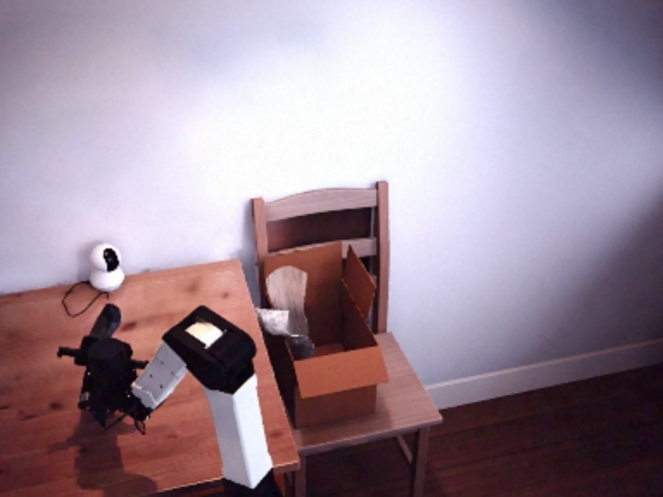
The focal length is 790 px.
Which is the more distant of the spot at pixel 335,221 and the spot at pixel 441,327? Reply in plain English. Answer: The spot at pixel 441,327 is further away.
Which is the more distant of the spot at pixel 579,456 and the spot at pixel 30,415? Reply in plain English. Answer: The spot at pixel 579,456 is further away.
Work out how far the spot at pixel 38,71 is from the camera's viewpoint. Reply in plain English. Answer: Depth: 1.74 m.
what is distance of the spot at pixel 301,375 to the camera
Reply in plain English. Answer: The depth is 1.87 m.
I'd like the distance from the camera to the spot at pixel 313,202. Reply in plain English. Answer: The depth is 2.11 m.
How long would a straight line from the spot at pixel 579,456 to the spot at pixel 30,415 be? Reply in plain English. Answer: About 1.71 m, straight-line.
